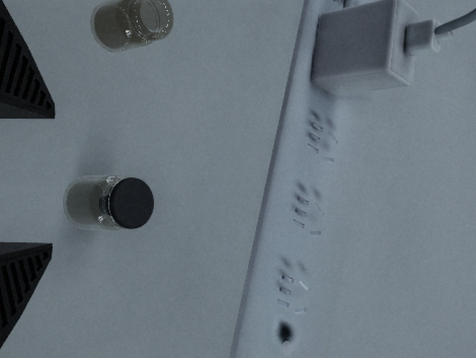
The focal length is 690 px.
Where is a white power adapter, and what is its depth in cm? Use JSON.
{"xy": [365, 45], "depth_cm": 35.8}
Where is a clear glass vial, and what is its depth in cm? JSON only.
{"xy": [81, 212], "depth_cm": 26.2}
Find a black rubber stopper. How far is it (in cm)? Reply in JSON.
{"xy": [124, 195], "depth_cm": 25.2}
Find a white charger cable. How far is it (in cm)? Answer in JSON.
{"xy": [419, 40], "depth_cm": 34.5}
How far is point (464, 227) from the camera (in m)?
0.512
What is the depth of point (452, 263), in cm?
49.8
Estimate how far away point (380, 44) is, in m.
0.351
